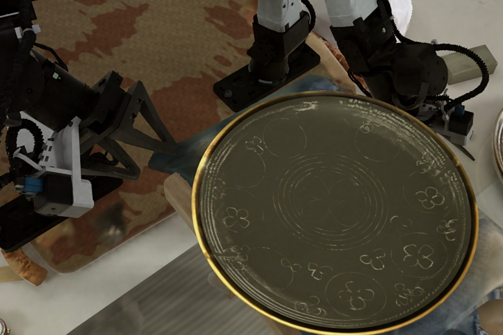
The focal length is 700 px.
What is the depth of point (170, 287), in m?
1.065
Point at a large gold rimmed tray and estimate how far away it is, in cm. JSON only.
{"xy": [317, 200], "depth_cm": 84.9}
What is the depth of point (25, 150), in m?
0.916
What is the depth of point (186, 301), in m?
1.054
